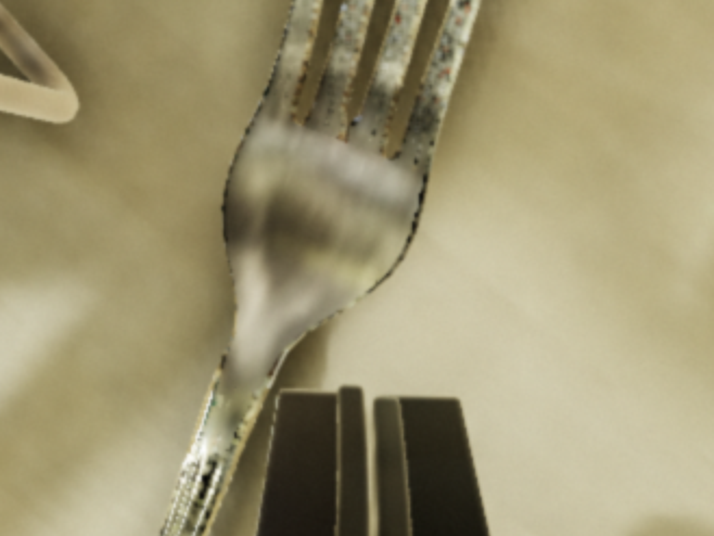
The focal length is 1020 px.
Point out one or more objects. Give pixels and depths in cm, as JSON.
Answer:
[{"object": "fork", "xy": [300, 183], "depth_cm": 14.1}]

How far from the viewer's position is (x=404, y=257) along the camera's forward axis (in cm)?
13.9

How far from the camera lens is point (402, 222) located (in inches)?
5.47

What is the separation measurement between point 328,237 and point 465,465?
0.247 feet

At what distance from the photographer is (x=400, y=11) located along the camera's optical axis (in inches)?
5.13

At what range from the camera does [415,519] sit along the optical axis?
0.062 metres

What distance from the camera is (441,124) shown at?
13.5cm

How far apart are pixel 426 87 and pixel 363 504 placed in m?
0.081

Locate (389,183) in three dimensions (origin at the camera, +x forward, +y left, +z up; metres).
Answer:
(0.139, -0.004, 0.011)

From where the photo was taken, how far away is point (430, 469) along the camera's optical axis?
2.66 inches

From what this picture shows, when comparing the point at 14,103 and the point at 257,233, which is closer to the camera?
the point at 14,103

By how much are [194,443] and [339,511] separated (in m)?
0.078

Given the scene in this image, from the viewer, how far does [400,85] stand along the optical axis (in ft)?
0.442

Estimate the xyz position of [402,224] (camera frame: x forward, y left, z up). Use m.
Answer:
(0.139, -0.006, 0.006)

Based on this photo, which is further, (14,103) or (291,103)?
(291,103)

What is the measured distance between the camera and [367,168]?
13.9cm
